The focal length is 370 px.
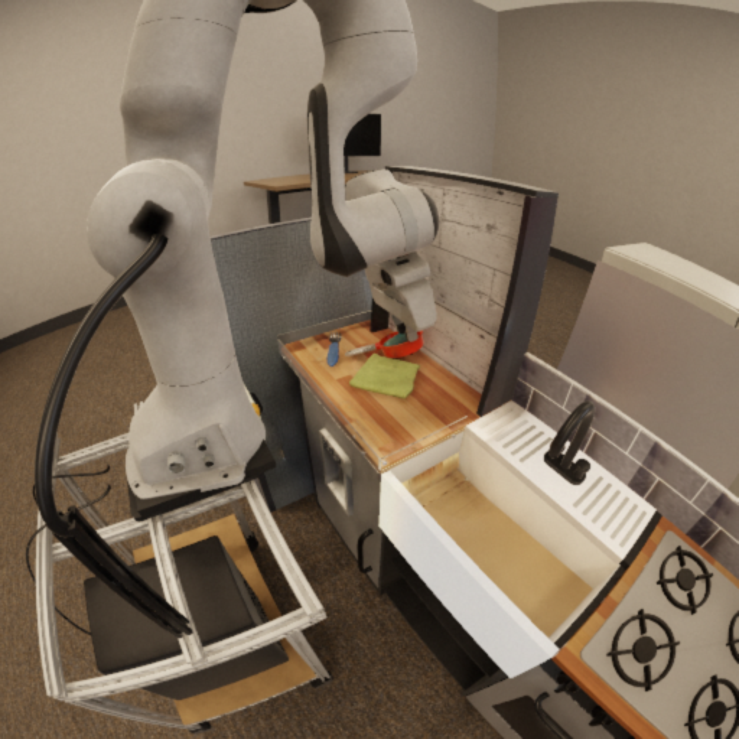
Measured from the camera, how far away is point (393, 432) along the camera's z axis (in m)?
0.560

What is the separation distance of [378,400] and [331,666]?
633 millimetres

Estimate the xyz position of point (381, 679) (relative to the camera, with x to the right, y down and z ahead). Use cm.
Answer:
(2.8, 69.4, 62.2)

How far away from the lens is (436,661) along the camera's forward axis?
0.653 meters

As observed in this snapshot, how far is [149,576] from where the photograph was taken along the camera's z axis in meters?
0.411

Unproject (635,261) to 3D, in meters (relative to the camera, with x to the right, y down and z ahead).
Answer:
(0.747, -0.301, 0.815)

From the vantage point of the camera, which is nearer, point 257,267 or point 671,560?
point 671,560

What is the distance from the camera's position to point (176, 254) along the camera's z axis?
0.259 metres

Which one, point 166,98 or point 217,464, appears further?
point 217,464

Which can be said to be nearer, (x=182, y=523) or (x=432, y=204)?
(x=432, y=204)

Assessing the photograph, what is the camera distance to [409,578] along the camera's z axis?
0.665 metres

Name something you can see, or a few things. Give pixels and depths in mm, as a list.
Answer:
- green cloth (380, 370): 674 mm
- red pot (399, 352): 693 mm

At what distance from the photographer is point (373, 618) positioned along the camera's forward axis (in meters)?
0.754

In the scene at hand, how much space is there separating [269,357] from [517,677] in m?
0.775

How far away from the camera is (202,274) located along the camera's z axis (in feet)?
1.067

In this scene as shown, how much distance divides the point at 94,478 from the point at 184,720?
0.967 meters

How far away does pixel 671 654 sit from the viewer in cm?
22.0

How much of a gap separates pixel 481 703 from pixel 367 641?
1.014 feet
